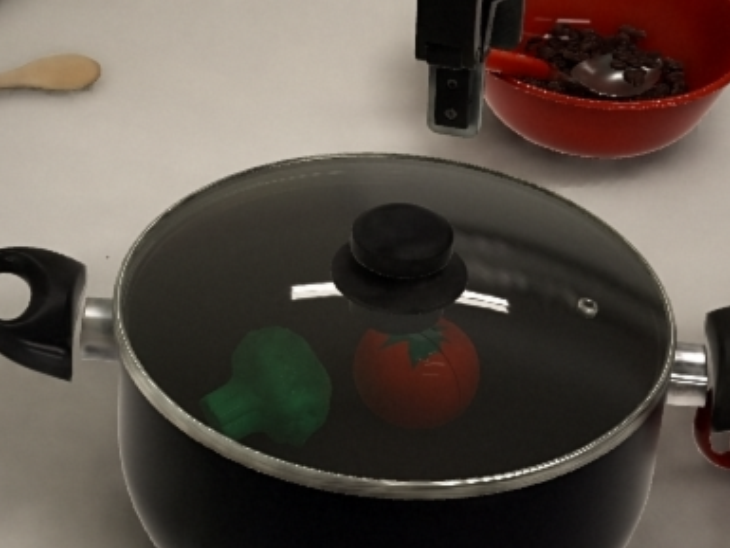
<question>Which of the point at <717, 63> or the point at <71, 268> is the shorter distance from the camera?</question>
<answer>The point at <71, 268>.</answer>
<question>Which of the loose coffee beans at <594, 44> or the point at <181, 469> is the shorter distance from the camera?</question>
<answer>The point at <181, 469>.</answer>
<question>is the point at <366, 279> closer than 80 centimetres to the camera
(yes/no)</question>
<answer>No.</answer>
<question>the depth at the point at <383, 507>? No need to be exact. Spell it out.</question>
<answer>One hundred fifty-two centimetres.</answer>
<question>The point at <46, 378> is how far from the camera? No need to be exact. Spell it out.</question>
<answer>One hundred seventy-five centimetres.</answer>
